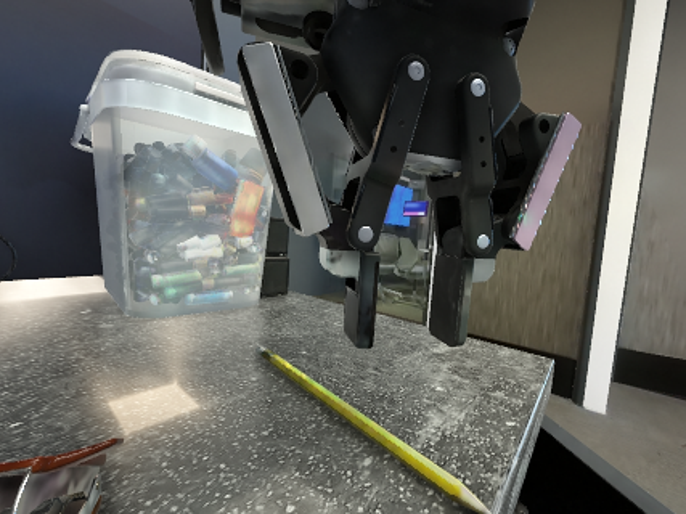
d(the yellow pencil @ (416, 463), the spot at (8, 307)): 17 inches
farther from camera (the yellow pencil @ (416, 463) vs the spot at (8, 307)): The spot at (8, 307)
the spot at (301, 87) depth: 4 inches
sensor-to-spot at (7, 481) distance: 3 inches
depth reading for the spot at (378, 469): 6 inches
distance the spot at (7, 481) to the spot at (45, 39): 24 inches
